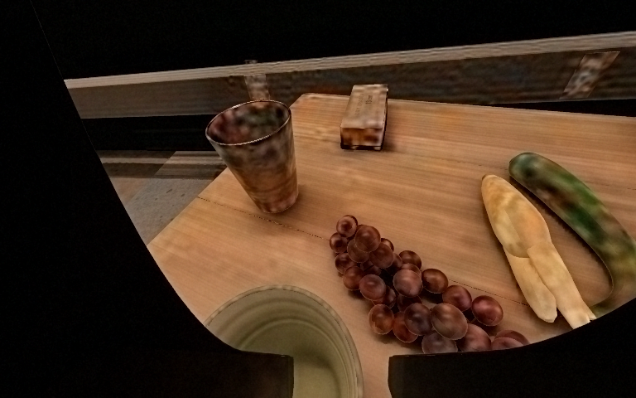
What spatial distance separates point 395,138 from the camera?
324 millimetres

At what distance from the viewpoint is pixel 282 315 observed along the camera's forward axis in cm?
13.3

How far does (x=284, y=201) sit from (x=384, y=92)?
232 millimetres

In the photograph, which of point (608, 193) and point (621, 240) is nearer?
point (621, 240)

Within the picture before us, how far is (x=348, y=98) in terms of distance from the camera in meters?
0.424

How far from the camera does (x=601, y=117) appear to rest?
29.9 cm

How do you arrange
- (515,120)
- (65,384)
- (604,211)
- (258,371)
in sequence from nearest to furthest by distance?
(65,384) < (258,371) < (604,211) < (515,120)

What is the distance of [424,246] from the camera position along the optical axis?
0.689ft

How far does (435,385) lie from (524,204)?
0.646ft

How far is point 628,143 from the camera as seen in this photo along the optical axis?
26.2 cm

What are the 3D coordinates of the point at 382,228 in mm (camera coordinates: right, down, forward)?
(62, 28, 229)

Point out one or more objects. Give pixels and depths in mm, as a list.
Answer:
- green vegetable [537,175]: 219 mm
- dark red grapes [407,321]: 146 mm
- dark cup [269,130]: 249 mm

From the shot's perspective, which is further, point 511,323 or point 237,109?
point 237,109

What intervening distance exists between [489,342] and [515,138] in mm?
266

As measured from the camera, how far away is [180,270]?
0.226m

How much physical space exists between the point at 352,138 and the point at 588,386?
0.982 feet

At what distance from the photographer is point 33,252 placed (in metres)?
0.018

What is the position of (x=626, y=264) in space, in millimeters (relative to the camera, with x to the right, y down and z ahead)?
(213, 45, 164)
